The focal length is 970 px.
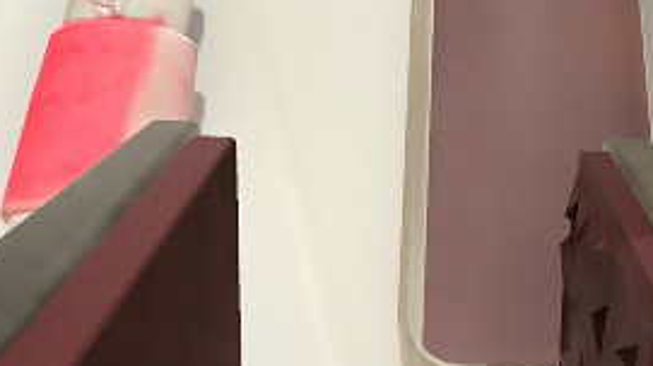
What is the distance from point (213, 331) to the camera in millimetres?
66

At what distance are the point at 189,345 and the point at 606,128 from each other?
0.082 meters

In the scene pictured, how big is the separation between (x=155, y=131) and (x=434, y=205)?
0.066 m

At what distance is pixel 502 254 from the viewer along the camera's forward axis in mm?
121

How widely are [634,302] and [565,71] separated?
8.4 cm

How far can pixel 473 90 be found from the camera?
13.1 centimetres

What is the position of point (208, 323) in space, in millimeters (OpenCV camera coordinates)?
(-8, 9, 65)

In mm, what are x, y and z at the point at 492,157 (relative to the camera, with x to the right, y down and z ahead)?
(22, -3, 125)

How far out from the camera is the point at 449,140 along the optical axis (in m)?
0.131

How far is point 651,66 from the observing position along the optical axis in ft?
0.449

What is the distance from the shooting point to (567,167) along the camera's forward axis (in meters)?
0.123

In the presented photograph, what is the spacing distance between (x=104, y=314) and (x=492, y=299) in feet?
0.267

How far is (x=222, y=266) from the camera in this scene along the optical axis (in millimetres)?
69

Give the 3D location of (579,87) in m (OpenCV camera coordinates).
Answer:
(0.034, -0.013, 0.127)

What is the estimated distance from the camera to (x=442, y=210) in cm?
12.8

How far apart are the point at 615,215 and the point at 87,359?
0.031 m

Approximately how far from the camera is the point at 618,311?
0.053 metres
